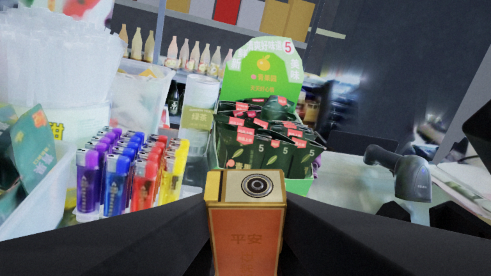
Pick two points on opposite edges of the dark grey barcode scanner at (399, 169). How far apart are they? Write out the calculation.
True size ≈ 6.9 cm
Edges: (394, 191), (403, 155)
Size in pixels = √((403 − 394)² + (191 − 155)²) = 37 px
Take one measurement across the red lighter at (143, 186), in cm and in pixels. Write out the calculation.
True size ≈ 2.2 cm
Edges: (132, 185), (154, 187)
Size in pixels = √((154 − 132)² + (187 − 185)²) = 22 px
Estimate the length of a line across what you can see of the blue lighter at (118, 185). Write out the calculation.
True size ≈ 2.1 cm
Edges: (105, 185), (127, 186)
Size in pixels = √((127 − 105)² + (186 − 185)²) = 22 px
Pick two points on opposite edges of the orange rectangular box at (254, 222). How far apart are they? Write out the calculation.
True size ≈ 1.7 cm
Edges: (207, 222), (284, 222)
Size in pixels = 284 − 207 = 77 px
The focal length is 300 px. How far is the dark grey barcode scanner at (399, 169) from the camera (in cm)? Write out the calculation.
Distance = focal length × true size / size in pixels = 300 × 6.9 / 37 = 55.9 cm
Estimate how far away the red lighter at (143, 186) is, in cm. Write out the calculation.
Distance = focal length × true size / size in pixels = 300 × 2.2 / 22 = 30.0 cm
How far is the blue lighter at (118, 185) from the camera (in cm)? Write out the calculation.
Distance = focal length × true size / size in pixels = 300 × 2.1 / 22 = 28.6 cm
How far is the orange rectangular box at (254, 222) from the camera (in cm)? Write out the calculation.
Distance = focal length × true size / size in pixels = 300 × 1.7 / 77 = 6.6 cm
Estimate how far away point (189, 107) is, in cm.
48.0
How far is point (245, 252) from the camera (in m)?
0.074
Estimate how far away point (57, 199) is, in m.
0.277
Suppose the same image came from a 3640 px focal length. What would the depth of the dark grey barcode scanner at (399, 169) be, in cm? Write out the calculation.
Distance = focal length × true size / size in pixels = 3640 × 6.9 / 37 = 678.8 cm
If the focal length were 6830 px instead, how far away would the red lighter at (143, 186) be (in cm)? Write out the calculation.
Distance = focal length × true size / size in pixels = 6830 × 2.2 / 22 = 683.0 cm
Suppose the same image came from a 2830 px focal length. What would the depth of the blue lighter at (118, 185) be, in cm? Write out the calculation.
Distance = focal length × true size / size in pixels = 2830 × 2.1 / 22 = 270.1 cm
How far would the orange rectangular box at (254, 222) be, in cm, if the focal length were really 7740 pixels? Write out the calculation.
Distance = focal length × true size / size in pixels = 7740 × 1.7 / 77 = 170.9 cm
